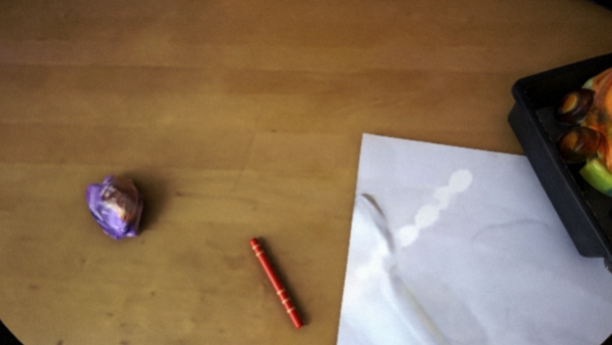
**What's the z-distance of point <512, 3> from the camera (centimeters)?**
45.4 cm

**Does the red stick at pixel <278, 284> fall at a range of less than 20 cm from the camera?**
No

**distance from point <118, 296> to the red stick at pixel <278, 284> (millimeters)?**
139 mm

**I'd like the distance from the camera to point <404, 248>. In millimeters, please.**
359 mm

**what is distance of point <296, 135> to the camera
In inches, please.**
15.7 in

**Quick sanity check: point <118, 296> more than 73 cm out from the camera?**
No

